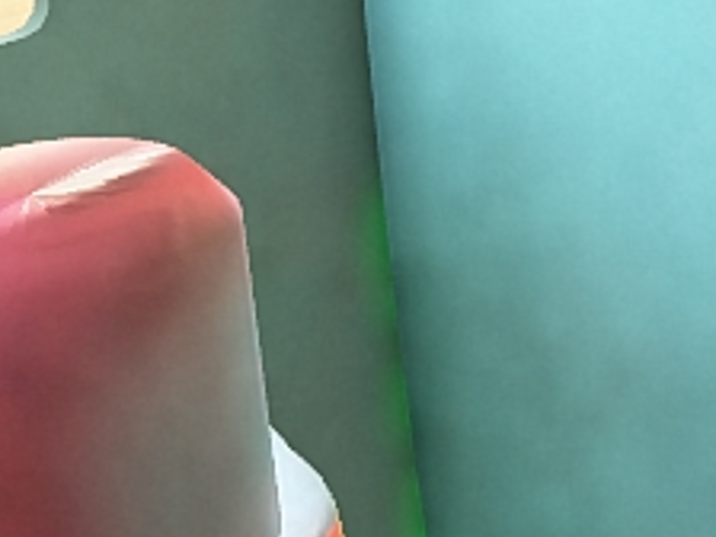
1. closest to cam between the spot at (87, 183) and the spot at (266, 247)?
spot at (87, 183)
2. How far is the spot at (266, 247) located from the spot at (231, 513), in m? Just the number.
0.312
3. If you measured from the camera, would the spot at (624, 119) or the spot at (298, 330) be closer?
spot at (624, 119)
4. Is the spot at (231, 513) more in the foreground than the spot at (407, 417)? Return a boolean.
True
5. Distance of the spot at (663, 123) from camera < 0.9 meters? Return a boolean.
True
